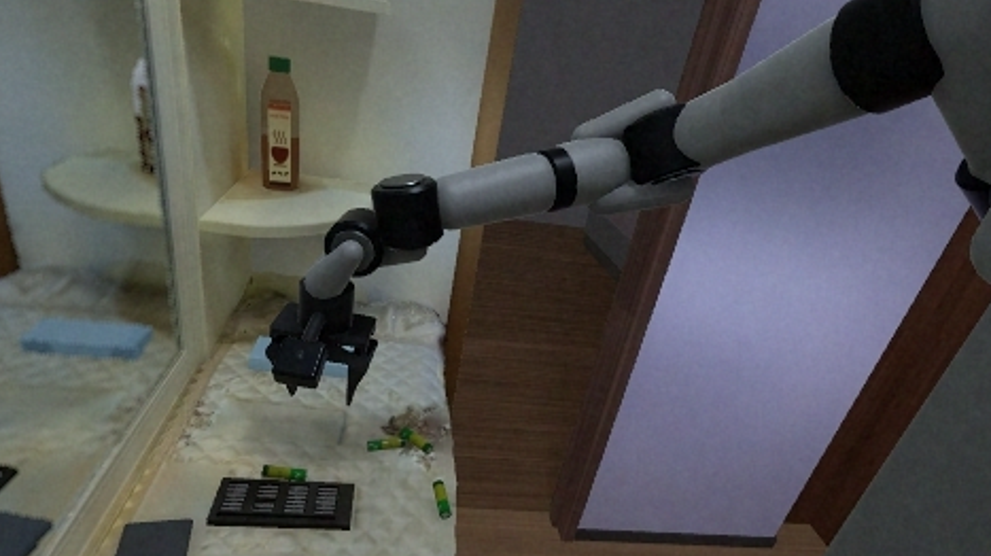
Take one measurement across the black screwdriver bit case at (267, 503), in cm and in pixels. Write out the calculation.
Actual span: about 14.7 cm
Endpoints: (212, 501), (351, 507)
Span in the image = sqrt((351 - 212)^2 + (507 - 501)^2) = 139 px
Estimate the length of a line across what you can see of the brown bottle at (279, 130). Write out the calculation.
Actual span: about 16.9 cm
Endpoints: (279, 72), (279, 190)
Span in the image = 190 - 72 = 118 px
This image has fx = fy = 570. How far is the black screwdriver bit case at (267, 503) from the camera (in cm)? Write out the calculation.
Depth = focal length * actual span / span in the image = 570 * 14.7 / 139 = 60.3 cm
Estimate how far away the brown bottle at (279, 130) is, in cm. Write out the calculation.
Depth = focal length * actual span / span in the image = 570 * 16.9 / 118 = 81.6 cm
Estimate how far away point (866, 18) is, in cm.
39.4
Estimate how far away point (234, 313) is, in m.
0.976
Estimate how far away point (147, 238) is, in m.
0.641
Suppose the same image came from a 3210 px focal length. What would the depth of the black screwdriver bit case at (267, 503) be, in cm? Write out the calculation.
Depth = focal length * actual span / span in the image = 3210 * 14.7 / 139 = 339.5 cm
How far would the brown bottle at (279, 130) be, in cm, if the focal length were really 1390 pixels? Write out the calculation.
Depth = focal length * actual span / span in the image = 1390 * 16.9 / 118 = 199.1 cm
